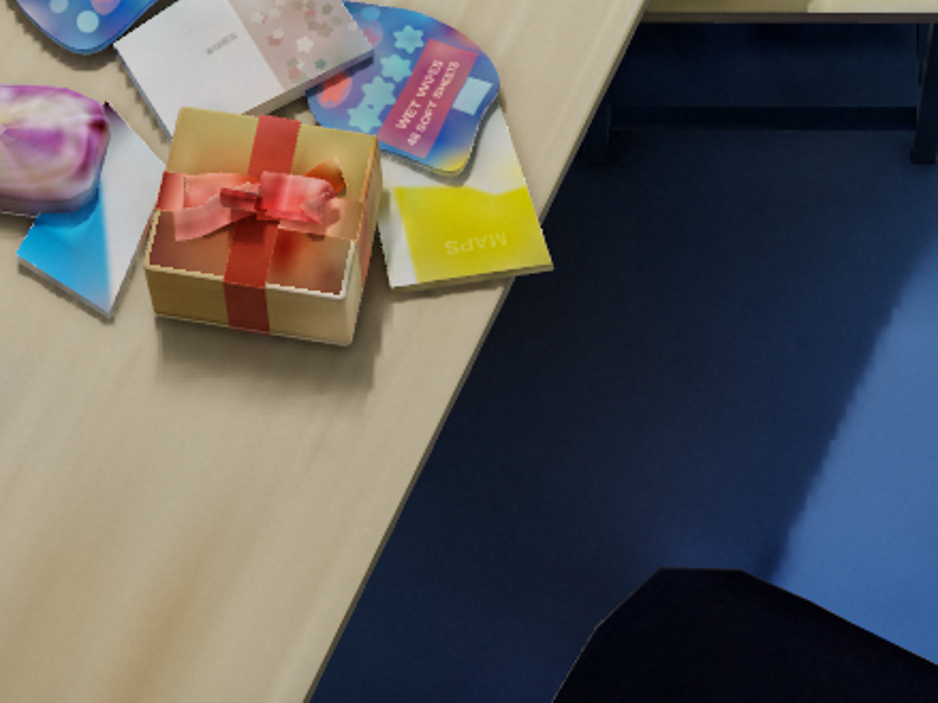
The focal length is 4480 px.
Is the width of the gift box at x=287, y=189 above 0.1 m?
yes
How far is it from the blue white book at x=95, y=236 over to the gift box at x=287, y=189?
0.23 m
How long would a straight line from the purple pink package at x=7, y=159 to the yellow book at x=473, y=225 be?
0.47 m
